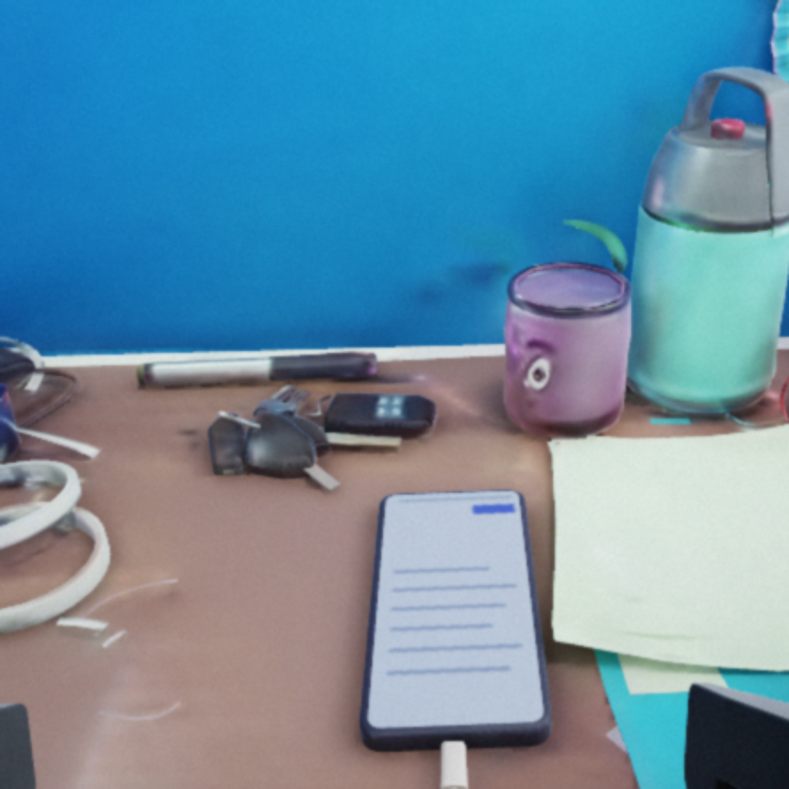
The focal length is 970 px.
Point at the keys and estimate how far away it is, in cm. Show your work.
Pixel: (300, 442)
Edges: (211, 424), (372, 446)
Apparent size = sqrt((372 - 211)^2 + (446 - 424)^2) = 162 px
Actual size ≈ 9.4 cm
Depth = focal length * actual size / apparent size = 970 * 9.4 / 162 = 56.3 cm
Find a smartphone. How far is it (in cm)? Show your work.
Pixel: (456, 672)
Edges: (369, 623), (540, 617)
Apparent size = sqrt((540 - 369)^2 + (623 - 617)^2) = 171 px
Actual size ≈ 7.5 cm
Depth = focal length * actual size / apparent size = 970 * 7.5 / 171 = 42.5 cm
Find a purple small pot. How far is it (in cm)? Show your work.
Pixel: (559, 374)
Edges: (505, 367), (625, 370)
Apparent size = sqrt((625 - 505)^2 + (370 - 367)^2) = 120 px
Actual size ≈ 6.9 cm
Depth = focal length * actual size / apparent size = 970 * 6.9 / 120 = 55.8 cm
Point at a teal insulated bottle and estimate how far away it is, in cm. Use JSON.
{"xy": [687, 284], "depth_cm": 54.1}
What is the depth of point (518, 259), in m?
0.635
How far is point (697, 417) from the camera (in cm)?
58.2
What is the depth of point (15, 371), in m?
0.624
